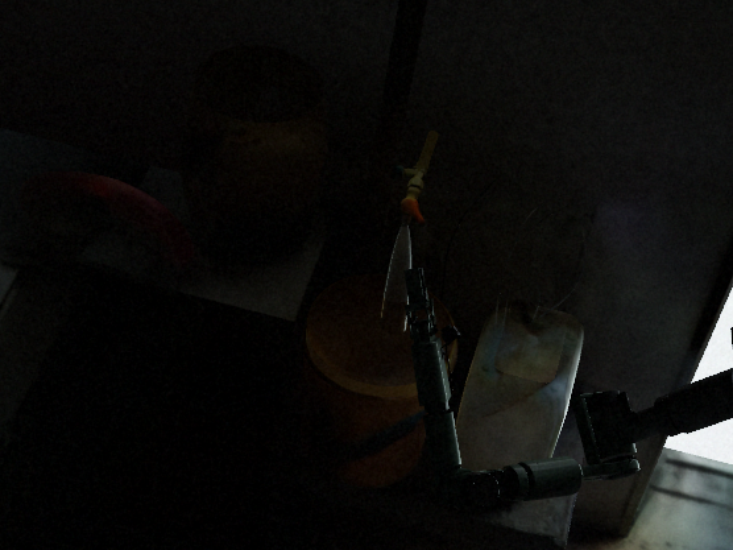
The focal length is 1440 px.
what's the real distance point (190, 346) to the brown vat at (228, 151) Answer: around 41 cm
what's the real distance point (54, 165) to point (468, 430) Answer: around 97 cm
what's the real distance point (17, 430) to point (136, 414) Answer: around 49 cm
